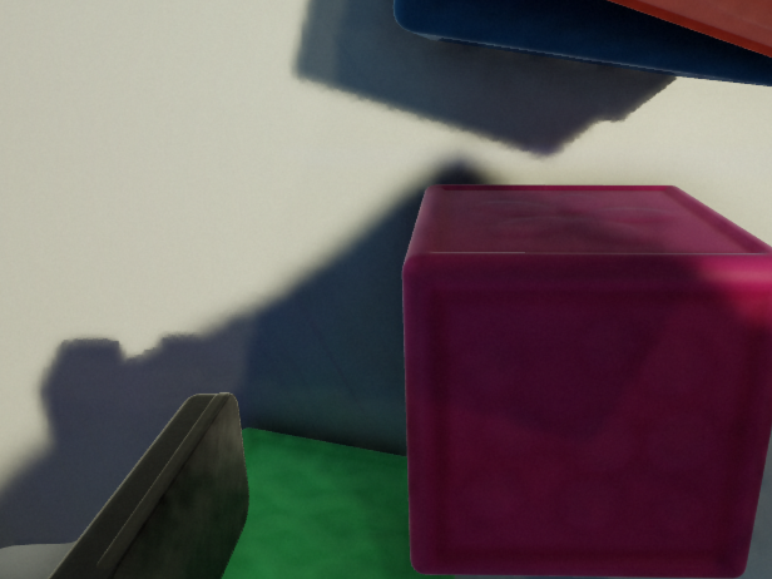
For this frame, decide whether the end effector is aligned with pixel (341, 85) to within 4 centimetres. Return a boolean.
False
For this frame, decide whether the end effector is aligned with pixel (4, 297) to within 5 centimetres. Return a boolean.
False
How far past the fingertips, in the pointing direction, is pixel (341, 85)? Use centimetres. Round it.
4 centimetres.
